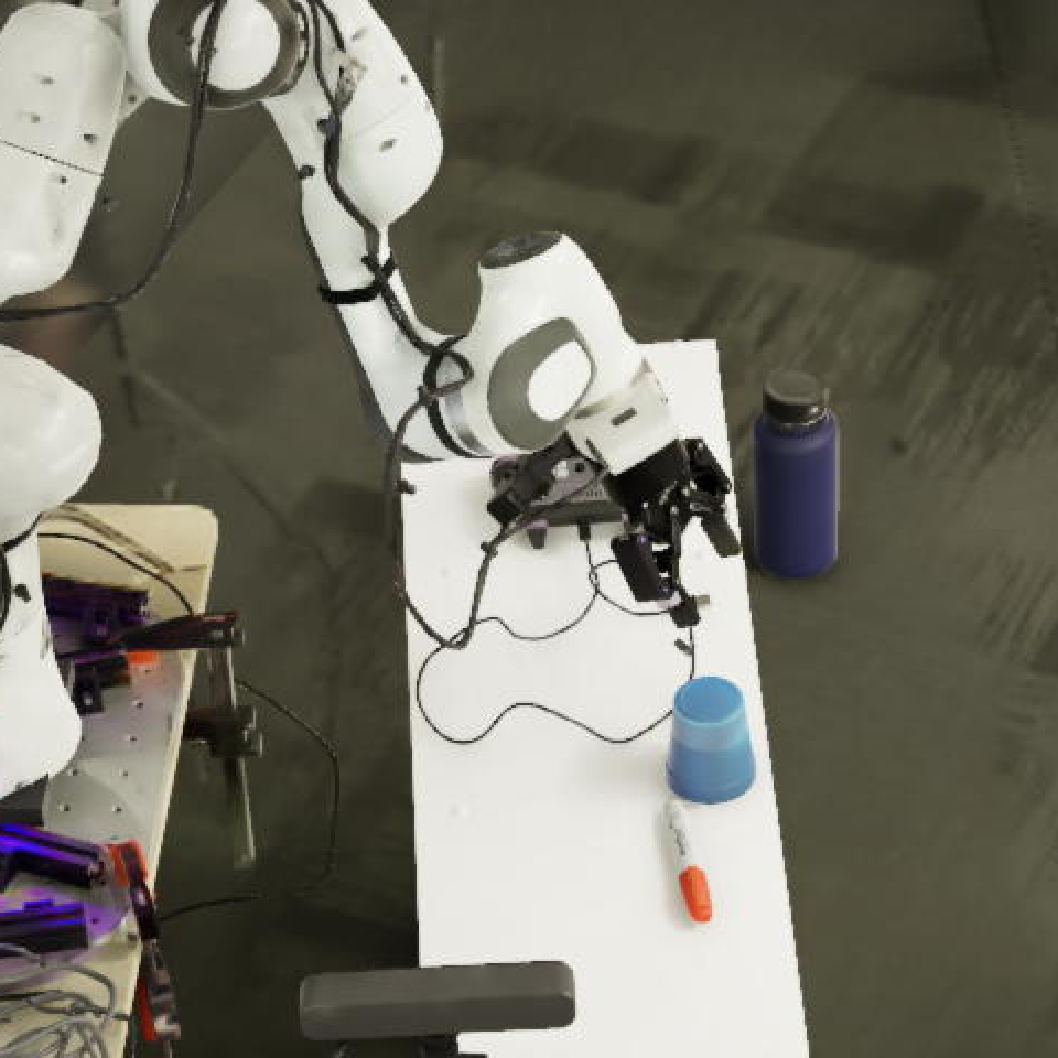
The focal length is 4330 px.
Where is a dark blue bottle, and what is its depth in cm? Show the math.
Position in the image: (801, 470)
Edge pixels: (753, 472), (837, 472)
Size in pixels = 837 - 753 = 84 px
Real size ~ 8.8 cm
Distance = focal length * real size / size in pixels = 4330 * 8.8 / 84 = 453.6 cm
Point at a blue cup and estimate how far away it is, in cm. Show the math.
Position in the image: (693, 757)
Edge pixels: (710, 677), (710, 804)
Size in pixels = 804 - 677 = 127 px
Real size ~ 10.4 cm
Distance = focal length * real size / size in pixels = 4330 * 10.4 / 127 = 354.6 cm
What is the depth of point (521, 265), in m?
3.336
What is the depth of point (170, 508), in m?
3.649
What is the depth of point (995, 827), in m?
4.367
